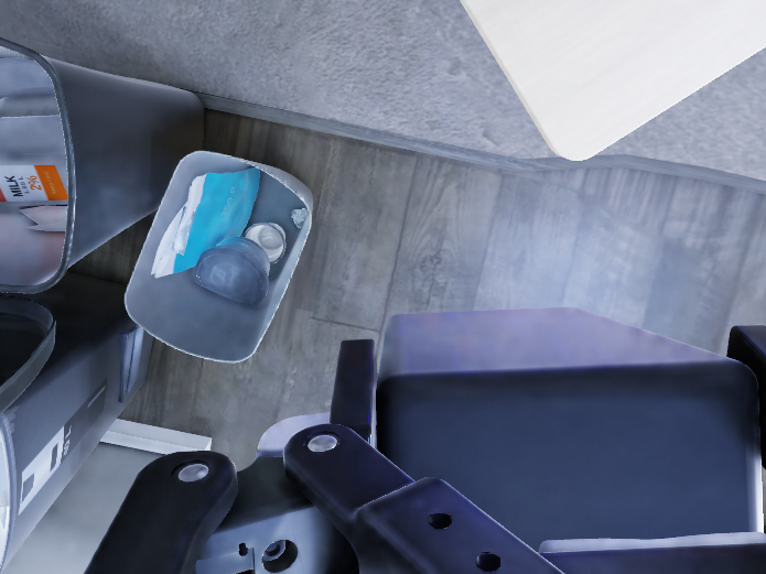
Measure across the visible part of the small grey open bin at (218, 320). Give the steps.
Actual size ≈ 20.9 cm
Edges: (150, 227), (288, 284)
Size in pixels = √((288 - 150)² + (284 - 227)²) = 149 px
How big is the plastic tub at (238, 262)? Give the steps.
Actual size ≈ 11.2 cm
Edges: (201, 253), (268, 280)
Size in pixels = √((268 - 201)² + (280 - 253)²) = 72 px
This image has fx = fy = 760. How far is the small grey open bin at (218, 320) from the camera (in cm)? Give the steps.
Distance = focal length × actual size / size in pixels = 760 × 20.9 / 149 = 106.6 cm
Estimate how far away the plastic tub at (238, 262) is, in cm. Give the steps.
Distance = focal length × actual size / size in pixels = 760 × 11.2 / 72 = 118.2 cm
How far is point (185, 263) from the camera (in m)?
1.173
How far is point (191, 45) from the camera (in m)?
1.267
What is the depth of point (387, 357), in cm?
17.6
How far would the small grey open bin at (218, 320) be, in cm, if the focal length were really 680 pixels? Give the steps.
Distance = focal length × actual size / size in pixels = 680 × 20.9 / 149 = 95.4 cm
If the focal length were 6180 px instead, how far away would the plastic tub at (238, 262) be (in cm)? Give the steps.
Distance = focal length × actual size / size in pixels = 6180 × 11.2 / 72 = 961.3 cm
